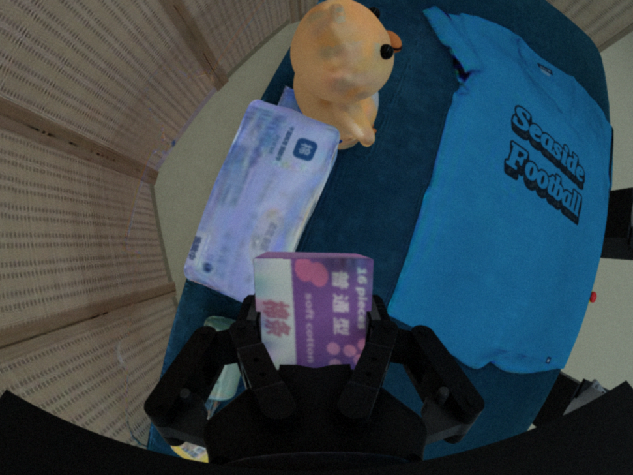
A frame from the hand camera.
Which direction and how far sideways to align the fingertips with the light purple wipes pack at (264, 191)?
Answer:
left by 4.4 cm
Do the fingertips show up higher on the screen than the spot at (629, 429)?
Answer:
yes
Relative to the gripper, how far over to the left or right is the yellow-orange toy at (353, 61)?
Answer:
right by 3.1 cm
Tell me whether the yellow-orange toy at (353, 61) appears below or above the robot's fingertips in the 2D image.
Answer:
above
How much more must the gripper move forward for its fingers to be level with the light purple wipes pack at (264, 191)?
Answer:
11.3 cm
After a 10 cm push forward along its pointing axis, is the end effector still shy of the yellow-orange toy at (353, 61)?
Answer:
no
